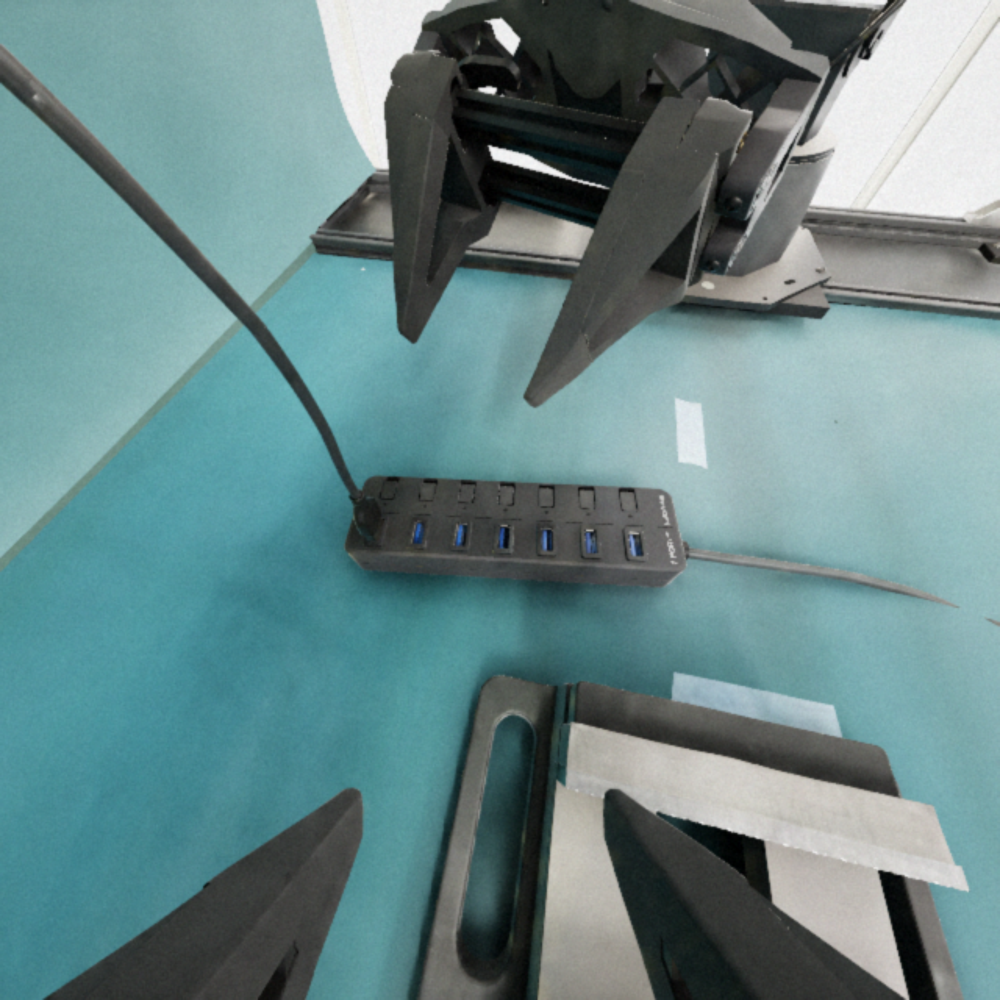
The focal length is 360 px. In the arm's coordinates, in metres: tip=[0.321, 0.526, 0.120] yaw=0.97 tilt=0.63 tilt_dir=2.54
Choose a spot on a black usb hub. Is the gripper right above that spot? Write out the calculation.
Black usb hub: at (633, 538)
Spot straight below the gripper: (491, 764)
Error right in the image ≈ 0.071 m
Error up in the image ≈ 0.093 m
Image right, in the arm's axes = (cos(yaw), sin(yaw)) = (cos(0.97), sin(0.97)) = (0.565, 0.825)
Image up, in the arm's axes = (-sin(yaw), cos(yaw)) = (-0.825, 0.565)
Move = error right × image right + error up × image up = 0.071 × (0.565, 0.825) + 0.093 × (-0.825, 0.565) = (-0.037, 0.111) m
New position = tip + move = (0.321, 0.526) + (-0.037, 0.111) = (0.284, 0.637) m
Length of the move = √((-0.037)² + 0.111²) = 0.117 m
Lined up (within 0.02 m)? 0.117 ≥ 0.02, so no
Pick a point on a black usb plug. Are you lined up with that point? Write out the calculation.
Black usb plug: at (369, 522)
Spot straight below the gripper: (491, 764)
Error right in the image ≈ -0.053 m
Error up in the image ≈ 0.090 m
Image right, in the arm's axes = (cos(yaw), sin(yaw)) = (cos(0.97), sin(0.97)) = (0.565, 0.825)
Image up, in the arm's axes = (-sin(yaw), cos(yaw)) = (-0.825, 0.565)
Move = error right × image right + error up × image up = -0.053 × (0.565, 0.825) + 0.090 × (-0.825, 0.565) = (-0.104, 0.007) m
New position = tip + move = (0.321, 0.526) + (-0.104, 0.007) = (0.217, 0.533) m
Length of the move = √((-0.104)² + 0.007²) = 0.104 m
Lined up (within 0.02 m)? 0.104 ≥ 0.02, so no
